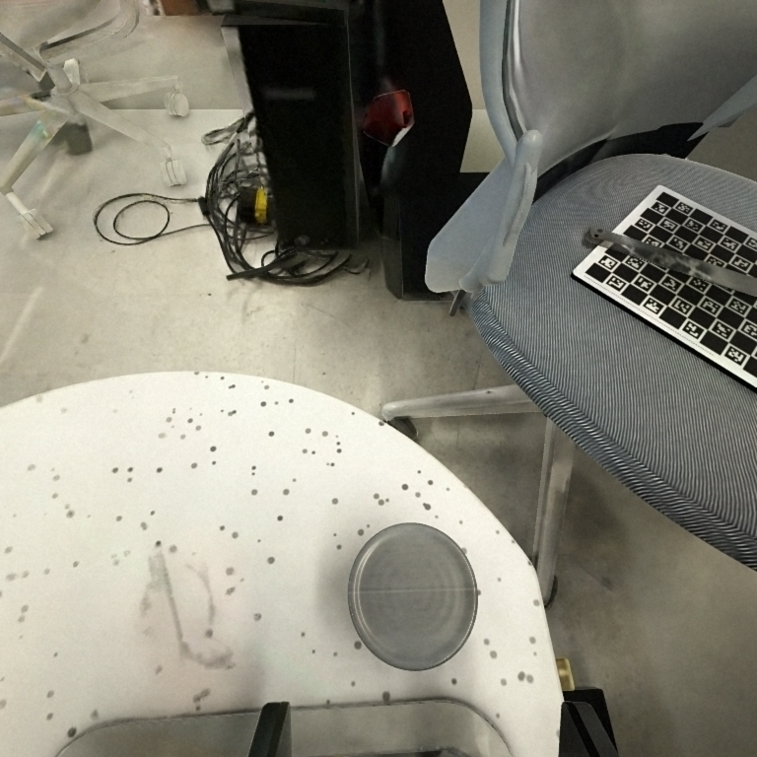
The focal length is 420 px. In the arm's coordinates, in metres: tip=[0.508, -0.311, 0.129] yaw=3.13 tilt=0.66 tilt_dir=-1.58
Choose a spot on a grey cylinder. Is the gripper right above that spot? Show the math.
Grey cylinder: at (429, 621)
Going straight down, the gripper lands at: (406, 674)
Gap right in the picture ≈ 0.005 m
Gap up in the picture ≈ 0.021 m
Picture right, in the arm's axes = (cos(yaw), sin(yaw)) = (cos(3.13), sin(3.13)) = (-1.000, 0.012)
Picture up, in the arm's axes = (-sin(yaw), cos(yaw)) = (-0.012, -1.000)
Move = gap right · picture right + gap up · picture up = 0.005 · (-1.000, 0.012) + 0.021 · (-0.012, -1.000) = (-0.005, -0.021) m
Goal = tip + move = (0.508, -0.311) + (-0.005, -0.021) = (0.503, -0.332) m
Length of the move = √((-0.005)² + (-0.021)²) = 0.022 m
Lined up (within 0.02 m)? 0.022 ≥ 0.02, so no
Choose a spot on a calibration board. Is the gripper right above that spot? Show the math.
Calibration board: at (701, 327)
Going straight down, the gripper lands at: (406, 674)
Gap right in the picture ≈ 0.291 m
Gap up in the picture ≈ 0.258 m
Picture right, in the arm's axes = (cos(yaw), sin(yaw)) = (cos(3.13), sin(3.13)) = (-1.000, 0.012)
Picture up, in the arm's axes = (-sin(yaw), cos(yaw)) = (-0.012, -1.000)
Move = gap right · picture right + gap up · picture up = 0.291 · (-1.000, 0.012) + 0.258 · (-0.012, -1.000) = (-0.294, -0.255) m
Goal = tip + move = (0.508, -0.311) + (-0.294, -0.255) = (0.214, -0.566) m
Length of the move = √((-0.294)² + (-0.255)²) = 0.389 m
Lined up (within 0.02 m)? 0.389 ≥ 0.02, so no
